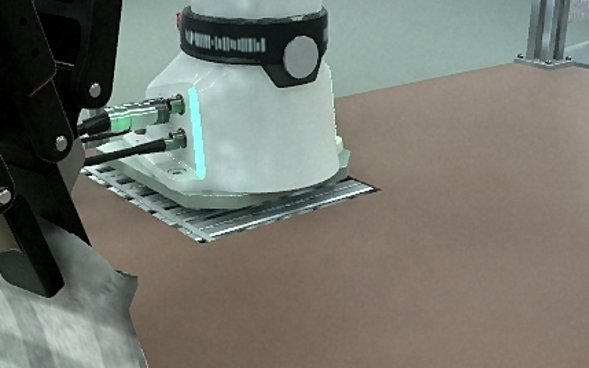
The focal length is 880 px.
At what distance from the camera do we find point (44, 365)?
0.306m

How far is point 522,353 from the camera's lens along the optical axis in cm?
53.4

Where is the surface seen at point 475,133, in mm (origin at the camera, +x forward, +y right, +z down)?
(970, 201, -55)

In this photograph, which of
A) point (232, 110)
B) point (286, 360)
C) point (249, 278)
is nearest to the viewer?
point (286, 360)

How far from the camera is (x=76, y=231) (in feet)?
0.876

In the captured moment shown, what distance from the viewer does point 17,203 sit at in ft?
0.798

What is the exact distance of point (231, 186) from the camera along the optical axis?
73.1cm

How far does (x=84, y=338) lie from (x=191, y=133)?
47.2 cm

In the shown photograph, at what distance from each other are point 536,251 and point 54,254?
0.491m

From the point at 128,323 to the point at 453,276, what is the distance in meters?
0.405

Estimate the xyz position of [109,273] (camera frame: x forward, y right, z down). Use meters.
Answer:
(0.263, -0.056, 0.027)

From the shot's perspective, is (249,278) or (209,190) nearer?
(249,278)

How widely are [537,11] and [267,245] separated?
2.505 feet

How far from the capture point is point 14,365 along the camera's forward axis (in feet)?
1.039

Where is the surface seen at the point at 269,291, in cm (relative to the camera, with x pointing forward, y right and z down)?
(61.1, -1.7, 7.6)

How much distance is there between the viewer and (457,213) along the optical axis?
0.750m

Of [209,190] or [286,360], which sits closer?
[286,360]

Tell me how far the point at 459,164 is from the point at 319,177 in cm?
19.0

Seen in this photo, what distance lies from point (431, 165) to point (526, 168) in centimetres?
9.3

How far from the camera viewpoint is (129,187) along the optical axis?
0.811 m

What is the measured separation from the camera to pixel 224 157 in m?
0.728

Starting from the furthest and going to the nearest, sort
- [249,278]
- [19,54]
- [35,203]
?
[249,278] > [35,203] > [19,54]

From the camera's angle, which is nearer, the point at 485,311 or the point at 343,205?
the point at 485,311
